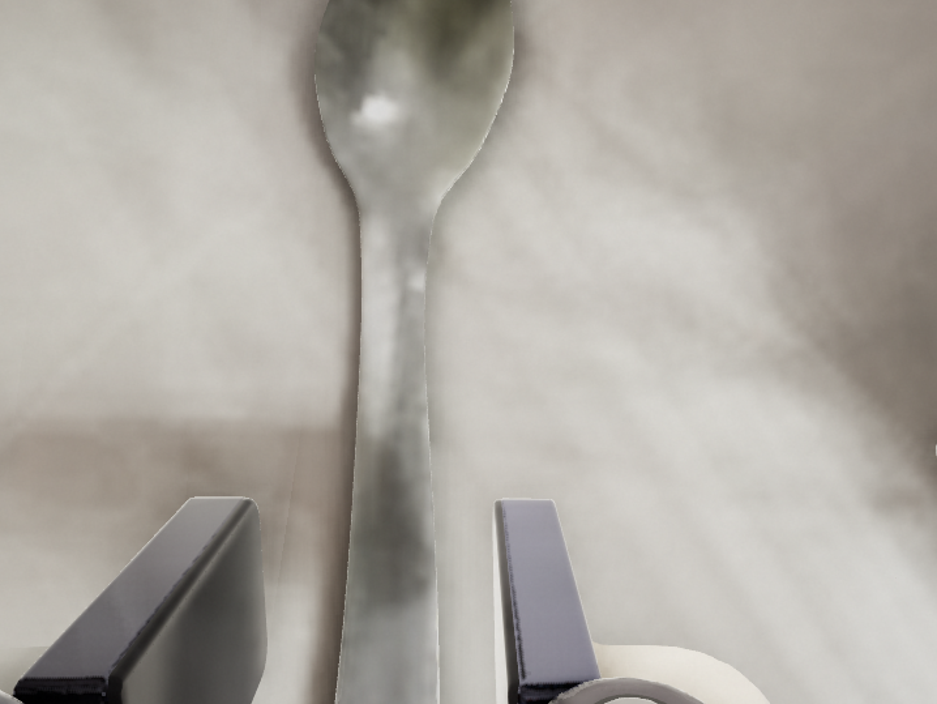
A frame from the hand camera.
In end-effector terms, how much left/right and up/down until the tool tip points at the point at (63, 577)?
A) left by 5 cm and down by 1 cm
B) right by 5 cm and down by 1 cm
A
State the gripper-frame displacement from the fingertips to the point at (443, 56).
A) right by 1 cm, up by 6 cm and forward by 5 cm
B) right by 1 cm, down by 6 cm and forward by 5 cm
A
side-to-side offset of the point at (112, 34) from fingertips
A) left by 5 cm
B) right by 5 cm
A
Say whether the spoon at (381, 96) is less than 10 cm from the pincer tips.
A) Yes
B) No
A
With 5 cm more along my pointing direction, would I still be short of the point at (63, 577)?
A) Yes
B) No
B
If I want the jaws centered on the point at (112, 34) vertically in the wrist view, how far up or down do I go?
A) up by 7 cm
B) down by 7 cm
A
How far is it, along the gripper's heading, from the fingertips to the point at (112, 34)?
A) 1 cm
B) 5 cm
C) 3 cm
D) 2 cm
B
